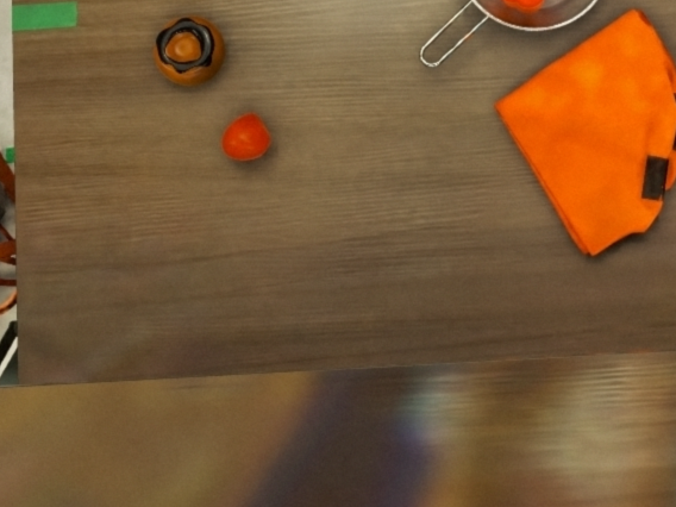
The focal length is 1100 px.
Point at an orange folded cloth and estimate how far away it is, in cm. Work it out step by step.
Location: (590, 114)
Opposite edges: (566, 54), (659, 210)
Size in pixels = √((659 - 566)² + (210 - 54)²) = 182 px
Physical size ≈ 15.8 cm
Distance = focal length · physical size / size in pixels = 1100 · 15.8 / 182 = 95.5 cm
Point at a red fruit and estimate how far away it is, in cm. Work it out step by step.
Location: (251, 144)
Opposite edges: (223, 149), (266, 128)
Size in pixels = √((266 - 223)² + (149 - 128)²) = 48 px
Physical size ≈ 4.2 cm
Distance = focal length · physical size / size in pixels = 1100 · 4.2 / 48 = 96.2 cm
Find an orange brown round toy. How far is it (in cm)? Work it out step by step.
Location: (179, 54)
Opposite edges: (153, 50), (224, 50)
Size in pixels = 224 - 153 = 71 px
Physical size ≈ 6.2 cm
Distance = focal length · physical size / size in pixels = 1100 · 6.2 / 71 = 96.1 cm
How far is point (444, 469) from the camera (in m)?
0.81
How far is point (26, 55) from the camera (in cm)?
100.2
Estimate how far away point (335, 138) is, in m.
0.98
